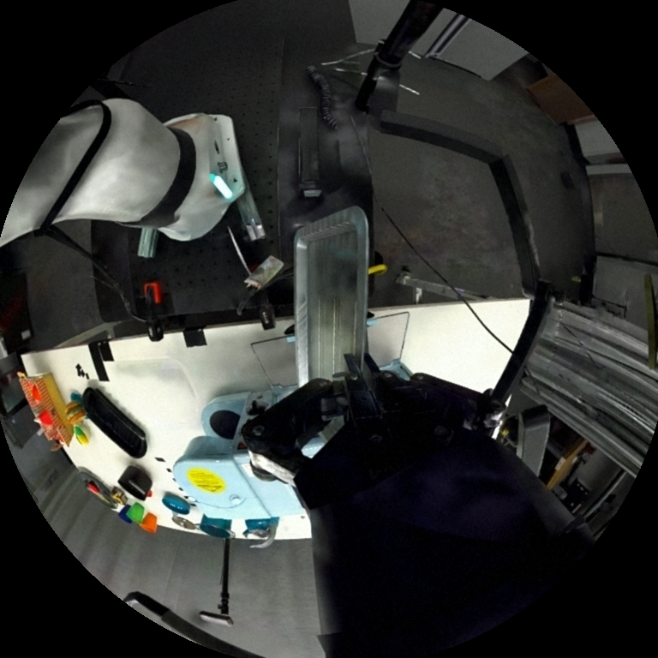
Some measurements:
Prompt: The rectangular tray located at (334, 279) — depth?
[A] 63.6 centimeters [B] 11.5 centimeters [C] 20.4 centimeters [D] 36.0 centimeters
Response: [C] 20.4 centimeters

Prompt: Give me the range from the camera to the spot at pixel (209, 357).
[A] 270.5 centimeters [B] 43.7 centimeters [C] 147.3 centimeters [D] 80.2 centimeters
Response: [B] 43.7 centimeters

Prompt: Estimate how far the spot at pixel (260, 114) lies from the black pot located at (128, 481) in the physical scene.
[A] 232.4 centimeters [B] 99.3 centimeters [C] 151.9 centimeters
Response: [B] 99.3 centimeters

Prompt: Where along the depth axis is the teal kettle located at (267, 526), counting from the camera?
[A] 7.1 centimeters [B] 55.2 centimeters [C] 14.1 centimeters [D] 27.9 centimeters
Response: [B] 55.2 centimeters

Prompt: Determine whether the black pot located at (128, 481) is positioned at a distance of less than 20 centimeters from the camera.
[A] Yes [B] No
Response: [B] No

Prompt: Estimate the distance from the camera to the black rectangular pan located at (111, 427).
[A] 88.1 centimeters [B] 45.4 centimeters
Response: [B] 45.4 centimeters

